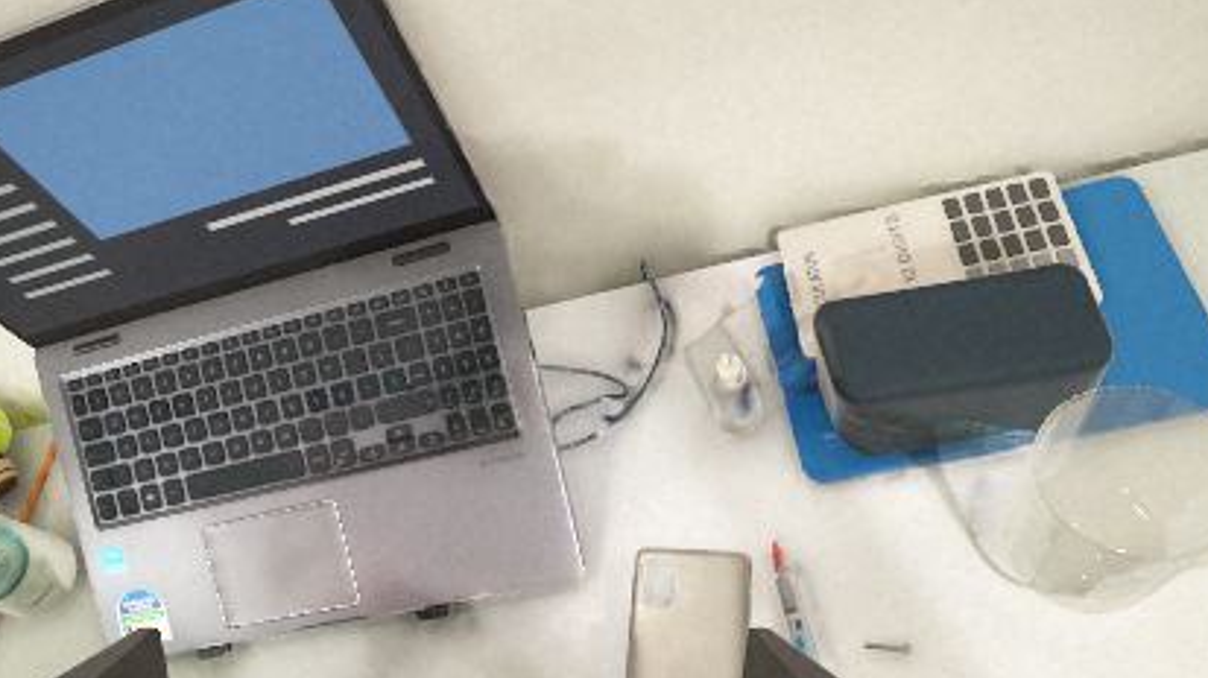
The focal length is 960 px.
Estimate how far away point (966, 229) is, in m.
0.613
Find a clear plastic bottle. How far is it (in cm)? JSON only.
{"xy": [747, 404], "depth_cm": 58.6}
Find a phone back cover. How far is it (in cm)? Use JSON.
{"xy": [665, 659], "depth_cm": 57.7}
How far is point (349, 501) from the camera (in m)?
0.641
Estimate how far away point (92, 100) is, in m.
0.511
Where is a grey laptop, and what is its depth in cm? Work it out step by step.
Position in the image: (197, 244)
Edge pixels: (60, 12), (301, 630)
Apparent span = sqrt((301 - 60)^2 + (630 - 12)^2) = 663 px
Physical span: about 41.0 cm
Depth = focal length * physical span / apparent span = 960 * 41.0 / 663 = 59.4 cm
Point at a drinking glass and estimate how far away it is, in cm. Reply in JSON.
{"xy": [1112, 515], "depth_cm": 52.4}
